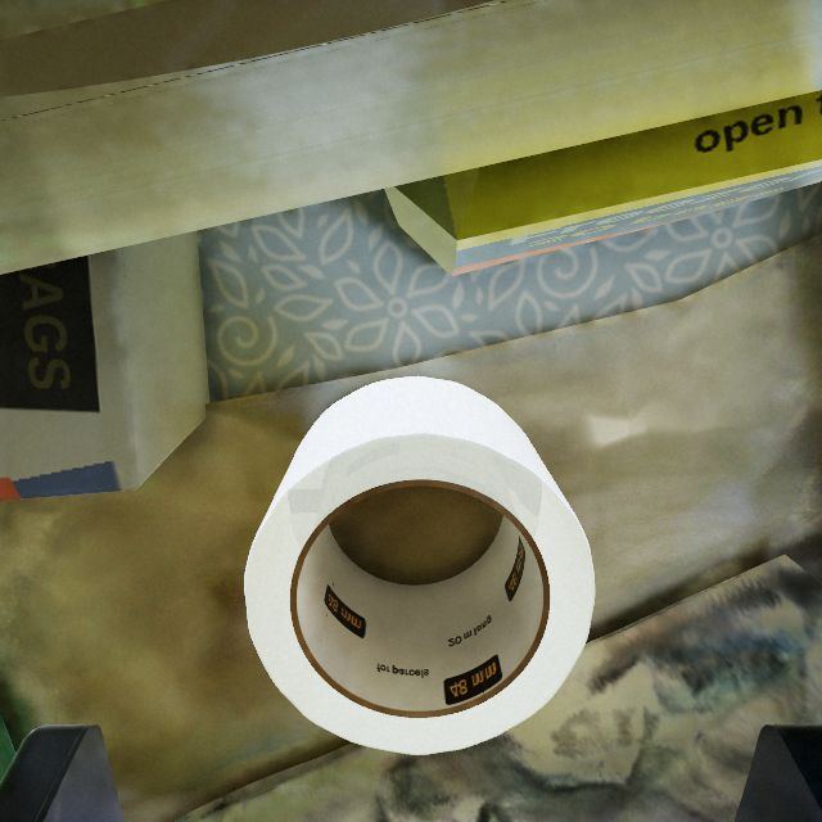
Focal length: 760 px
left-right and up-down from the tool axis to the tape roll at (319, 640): 2 centimeters to the left, then 2 centimeters down
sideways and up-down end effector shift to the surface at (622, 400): 4 centimeters to the right, then 0 centimeters up
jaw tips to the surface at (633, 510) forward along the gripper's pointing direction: 8 centimeters
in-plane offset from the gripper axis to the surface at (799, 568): 8 centimeters to the right, then 3 centimeters down
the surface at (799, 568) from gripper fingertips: 11 centimeters
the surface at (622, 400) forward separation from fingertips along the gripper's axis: 8 centimeters
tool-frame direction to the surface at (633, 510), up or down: down
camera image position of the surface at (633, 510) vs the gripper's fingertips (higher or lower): higher
